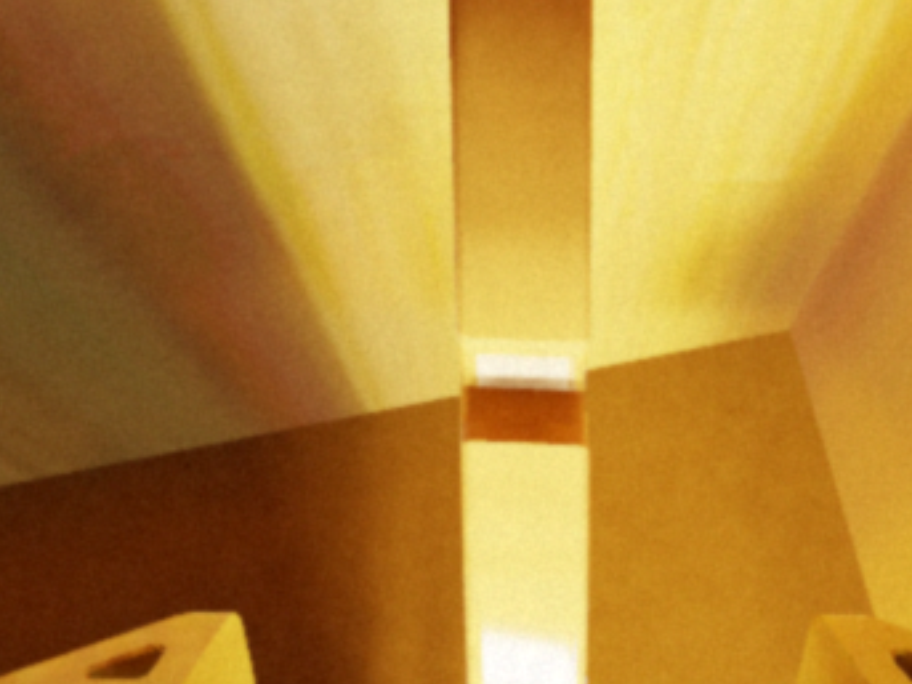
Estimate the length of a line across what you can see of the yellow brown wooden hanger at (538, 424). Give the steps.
True span ~ 1.4 cm
Edge pixels: (460, 424), (587, 424)
Span in the image = 587 - 460 = 127 px
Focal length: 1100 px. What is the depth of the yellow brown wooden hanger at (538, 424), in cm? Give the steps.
Depth = focal length * true span / span in the image = 1100 * 1.4 / 127 = 12.1 cm
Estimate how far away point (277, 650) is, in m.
1.19
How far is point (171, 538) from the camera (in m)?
1.22
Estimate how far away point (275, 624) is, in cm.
119.6
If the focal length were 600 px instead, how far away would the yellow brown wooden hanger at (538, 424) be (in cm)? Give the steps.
Depth = focal length * true span / span in the image = 600 * 1.4 / 127 = 6.6 cm
